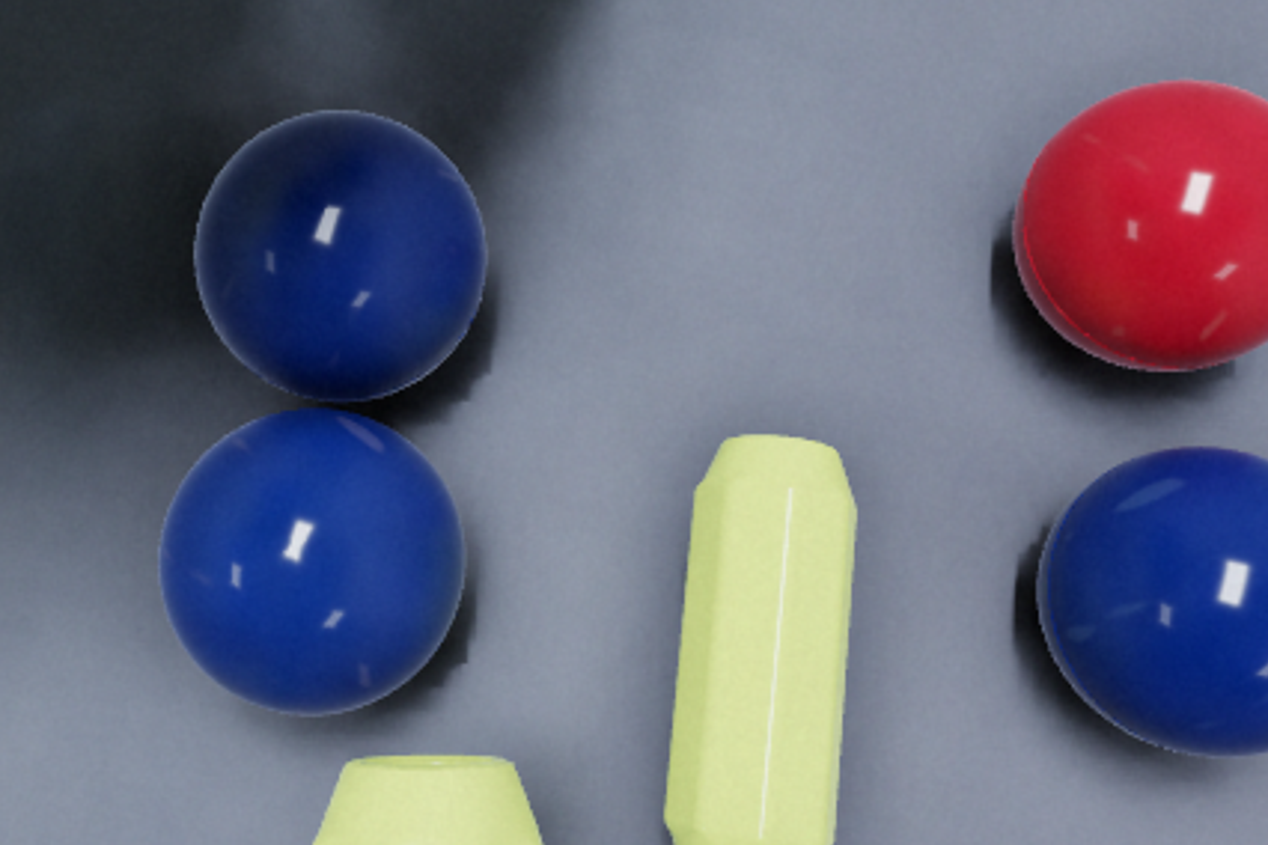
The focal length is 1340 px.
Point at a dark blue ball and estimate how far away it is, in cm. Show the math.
Pixel: (1227, 554)
Edge pixels: (1211, 446), (1211, 758)
Span in pixels = 758 - 446 = 312 px
Physical span: about 3.3 cm
Depth = focal length * physical span / span in pixels = 1340 * 3.3 / 312 = 14.2 cm
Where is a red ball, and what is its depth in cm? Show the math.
Pixel: (1174, 230)
Edge pixels: (1175, 81), (1175, 371)
Span in pixels = 371 - 81 = 290 px
Physical span: about 3.3 cm
Depth = focal length * physical span / span in pixels = 1340 * 3.3 / 290 = 15.2 cm
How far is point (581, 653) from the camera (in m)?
0.167
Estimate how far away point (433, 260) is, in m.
0.147
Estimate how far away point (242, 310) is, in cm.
14.8
